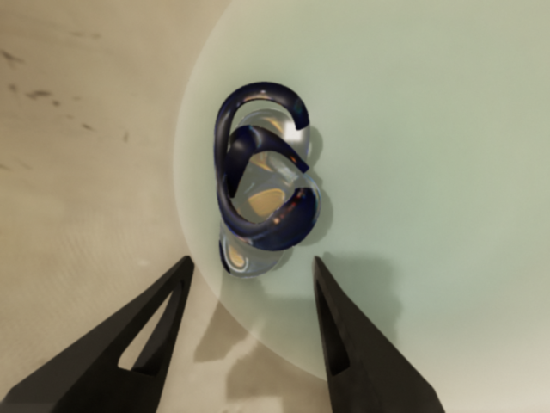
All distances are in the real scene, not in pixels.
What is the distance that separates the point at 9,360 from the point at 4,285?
0.040m

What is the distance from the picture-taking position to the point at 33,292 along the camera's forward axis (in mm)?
101

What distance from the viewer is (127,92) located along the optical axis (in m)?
0.117

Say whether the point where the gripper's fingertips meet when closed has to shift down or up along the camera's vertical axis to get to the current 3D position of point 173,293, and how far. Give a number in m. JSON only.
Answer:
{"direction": "down", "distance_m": 0.018}

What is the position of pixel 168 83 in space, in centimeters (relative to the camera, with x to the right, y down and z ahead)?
(-7.7, -8.9, 12.4)

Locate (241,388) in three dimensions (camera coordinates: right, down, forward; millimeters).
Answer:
(-25, 138, 129)

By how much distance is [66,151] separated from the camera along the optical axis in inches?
4.28

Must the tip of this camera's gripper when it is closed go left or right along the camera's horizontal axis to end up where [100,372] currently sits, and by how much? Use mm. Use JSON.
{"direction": "left", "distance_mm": 47}

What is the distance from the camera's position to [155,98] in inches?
4.91

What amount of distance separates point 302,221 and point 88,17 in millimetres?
165

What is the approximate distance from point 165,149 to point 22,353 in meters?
0.144

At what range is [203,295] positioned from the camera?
0.149 meters

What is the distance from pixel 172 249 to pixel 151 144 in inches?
3.44

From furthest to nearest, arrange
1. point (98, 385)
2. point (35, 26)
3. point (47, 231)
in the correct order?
point (47, 231) → point (35, 26) → point (98, 385)

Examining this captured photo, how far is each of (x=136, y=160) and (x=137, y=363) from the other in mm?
132

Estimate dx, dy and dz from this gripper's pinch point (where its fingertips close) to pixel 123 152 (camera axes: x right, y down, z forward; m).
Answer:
(-0.096, -0.079, 0.001)

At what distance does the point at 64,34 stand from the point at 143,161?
0.072 m

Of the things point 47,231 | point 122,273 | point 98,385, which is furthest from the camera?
point 122,273

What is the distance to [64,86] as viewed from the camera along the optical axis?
0.329ft

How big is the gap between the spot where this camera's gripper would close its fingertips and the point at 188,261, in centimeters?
4.4

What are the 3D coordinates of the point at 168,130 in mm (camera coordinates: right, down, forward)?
(-85, -60, 135)

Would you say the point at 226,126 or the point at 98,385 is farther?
the point at 226,126

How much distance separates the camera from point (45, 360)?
0.320ft

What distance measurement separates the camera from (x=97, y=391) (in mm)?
61

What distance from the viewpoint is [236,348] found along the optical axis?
141 millimetres

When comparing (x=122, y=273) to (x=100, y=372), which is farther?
(x=122, y=273)

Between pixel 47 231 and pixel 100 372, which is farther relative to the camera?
pixel 47 231
